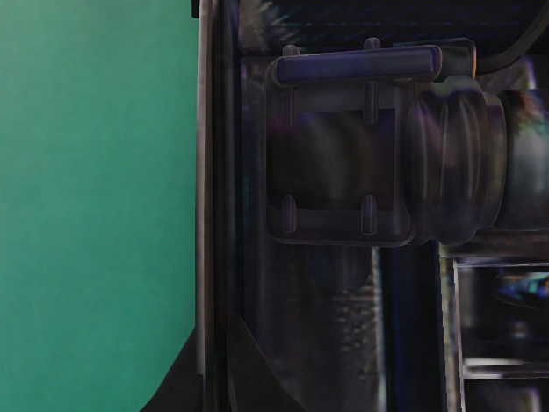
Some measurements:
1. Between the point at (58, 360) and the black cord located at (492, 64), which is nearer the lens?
Should be the black cord located at (492, 64).
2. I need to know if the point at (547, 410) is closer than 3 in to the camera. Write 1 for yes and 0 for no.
0
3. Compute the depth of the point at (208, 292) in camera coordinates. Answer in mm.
96 mm.
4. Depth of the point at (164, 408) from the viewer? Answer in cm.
It's roughly 7.2 cm from the lens.
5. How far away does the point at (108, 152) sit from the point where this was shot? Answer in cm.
Close to 17.0 cm.
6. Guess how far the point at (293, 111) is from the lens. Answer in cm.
Somewhere near 9.9 cm.
